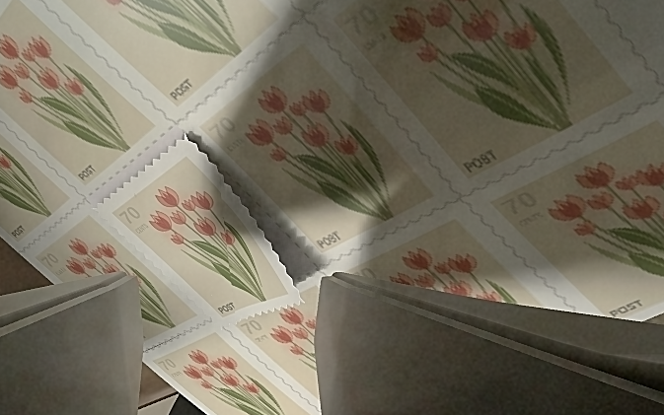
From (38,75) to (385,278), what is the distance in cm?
4.9

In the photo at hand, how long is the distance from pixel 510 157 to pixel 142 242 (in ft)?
0.167

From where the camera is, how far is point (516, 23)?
0.249ft

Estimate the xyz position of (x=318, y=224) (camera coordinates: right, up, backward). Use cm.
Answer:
(-0.2, -0.2, -9.9)

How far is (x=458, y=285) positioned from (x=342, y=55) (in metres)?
0.031

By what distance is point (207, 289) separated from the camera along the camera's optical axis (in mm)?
111

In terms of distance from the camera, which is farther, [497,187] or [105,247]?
[105,247]

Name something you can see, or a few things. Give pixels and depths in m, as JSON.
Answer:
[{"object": "single postage stamp", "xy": [241, 274], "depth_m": 0.106}]

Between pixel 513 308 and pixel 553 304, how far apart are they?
1.87 inches

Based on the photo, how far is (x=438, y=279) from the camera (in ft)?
0.321

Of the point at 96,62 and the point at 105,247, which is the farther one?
the point at 105,247

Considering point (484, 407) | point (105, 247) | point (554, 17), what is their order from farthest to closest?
1. point (105, 247)
2. point (554, 17)
3. point (484, 407)

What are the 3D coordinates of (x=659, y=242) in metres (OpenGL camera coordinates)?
(0.033, -0.004, -0.088)

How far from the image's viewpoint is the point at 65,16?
8.9cm

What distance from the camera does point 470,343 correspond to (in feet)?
0.139

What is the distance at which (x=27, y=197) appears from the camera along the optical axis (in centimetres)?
11.3

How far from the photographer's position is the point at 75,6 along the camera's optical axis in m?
0.087

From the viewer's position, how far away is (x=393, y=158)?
0.089 metres
